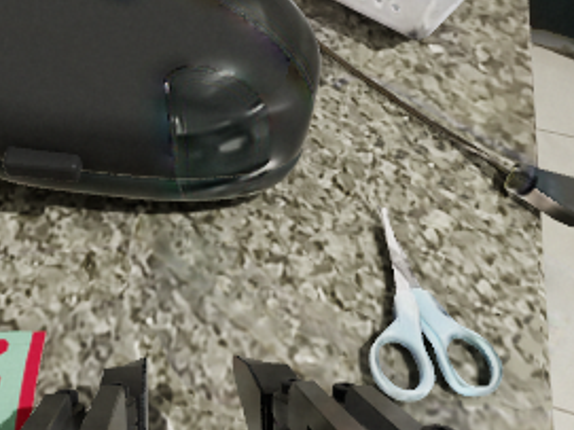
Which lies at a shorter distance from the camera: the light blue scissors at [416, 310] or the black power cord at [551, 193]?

It's the light blue scissors.

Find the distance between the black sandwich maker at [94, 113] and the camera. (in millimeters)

Around 250 mm.

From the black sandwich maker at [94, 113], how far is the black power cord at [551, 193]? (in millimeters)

About 232 mm, straight-line.

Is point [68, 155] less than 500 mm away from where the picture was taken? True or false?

true

